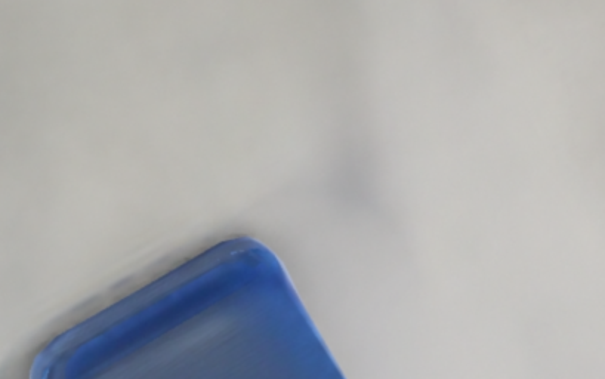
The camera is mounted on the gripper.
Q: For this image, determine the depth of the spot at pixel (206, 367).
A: approximately 24 centimeters
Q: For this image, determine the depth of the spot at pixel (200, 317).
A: approximately 26 centimeters
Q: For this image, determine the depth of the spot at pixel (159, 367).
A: approximately 25 centimeters
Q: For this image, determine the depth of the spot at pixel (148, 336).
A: approximately 26 centimeters
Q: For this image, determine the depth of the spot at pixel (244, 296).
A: approximately 26 centimeters
